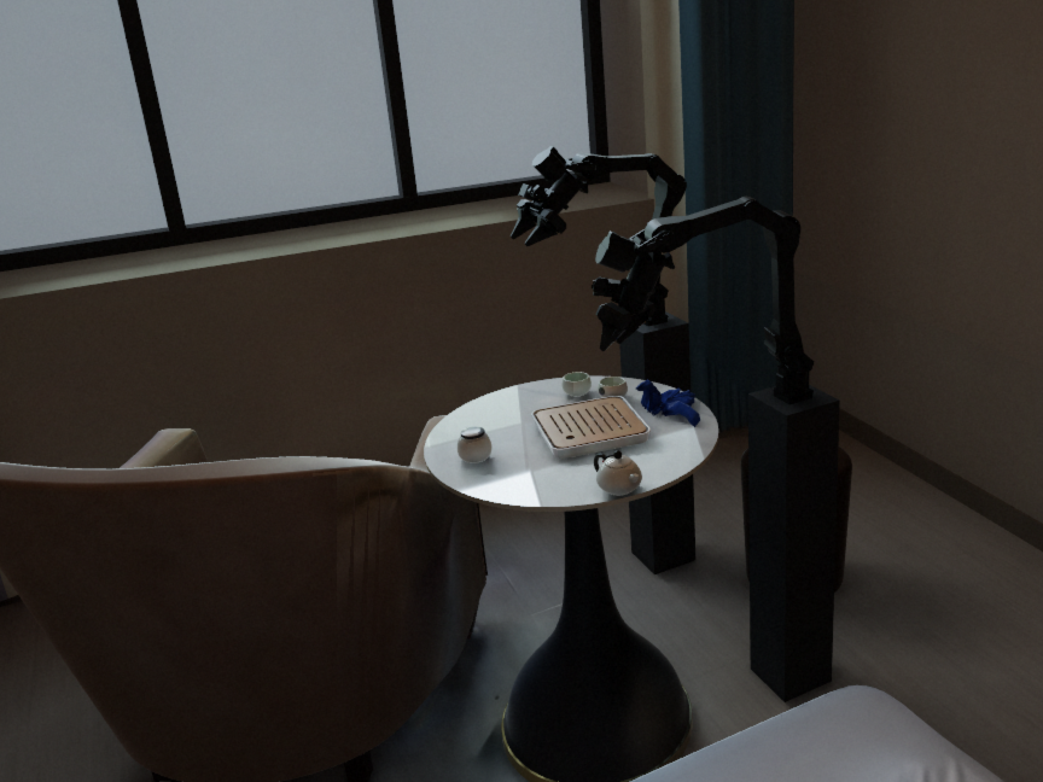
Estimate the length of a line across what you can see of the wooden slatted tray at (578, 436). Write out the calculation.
True span ≈ 18.9 cm
Edges: (545, 430), (634, 414)
Span in pixels = √((634 − 545)² + (430 − 414)²) = 90 px
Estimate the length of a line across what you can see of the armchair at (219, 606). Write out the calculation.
True span ≈ 96.8 cm
Edges: (32, 616), (481, 594)
Span in pixels = √((481 − 32)² + (616 − 594)²) = 450 px
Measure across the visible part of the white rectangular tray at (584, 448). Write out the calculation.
True span ≈ 20.9 cm
Edges: (542, 435), (640, 416)
Span in pixels = √((640 − 542)² + (435 − 416)²) = 100 px
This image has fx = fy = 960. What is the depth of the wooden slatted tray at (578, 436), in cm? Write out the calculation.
Depth = focal length × true span / span in pixels = 960 × 18.9 / 90 = 201.6 cm
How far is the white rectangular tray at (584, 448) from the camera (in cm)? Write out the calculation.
Depth = focal length × true span / span in pixels = 960 × 20.9 / 100 = 200.6 cm
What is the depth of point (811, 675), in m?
2.29
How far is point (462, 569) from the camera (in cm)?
236.8
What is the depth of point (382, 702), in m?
2.00
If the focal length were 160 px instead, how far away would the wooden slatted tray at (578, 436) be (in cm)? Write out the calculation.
Depth = focal length × true span / span in pixels = 160 × 18.9 / 90 = 33.6 cm
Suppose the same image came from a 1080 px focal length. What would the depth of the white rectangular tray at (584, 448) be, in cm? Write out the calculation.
Depth = focal length × true span / span in pixels = 1080 × 20.9 / 100 = 225.7 cm
